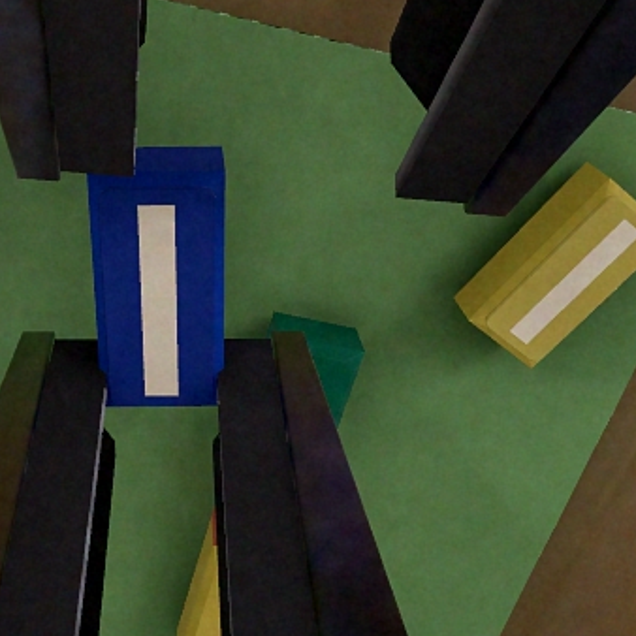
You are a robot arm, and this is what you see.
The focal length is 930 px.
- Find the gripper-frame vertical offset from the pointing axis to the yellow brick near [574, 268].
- up by 4 millimetres
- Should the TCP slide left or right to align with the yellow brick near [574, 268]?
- right
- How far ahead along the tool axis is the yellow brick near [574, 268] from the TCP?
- 33 millimetres
